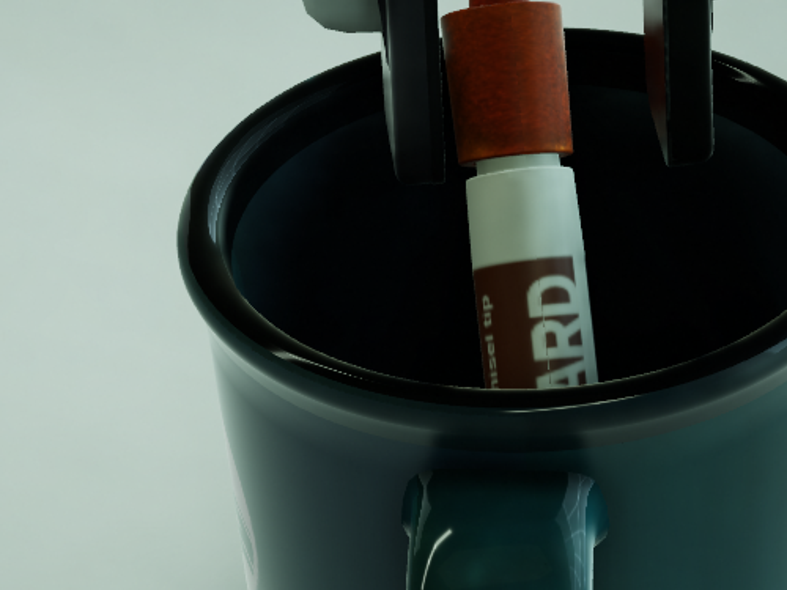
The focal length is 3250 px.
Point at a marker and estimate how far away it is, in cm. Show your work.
Pixel: (518, 250)
Endpoints: (473, 278), (585, 266)
Size in pixels = sqrt((585 - 473)^2 + (278 - 266)^2) = 113 px
True size ≈ 1.7 cm
Depth = focal length * true size / size in pixels = 3250 * 1.7 / 113 = 48.9 cm
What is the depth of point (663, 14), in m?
0.46
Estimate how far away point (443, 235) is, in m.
0.54
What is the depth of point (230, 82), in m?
0.70
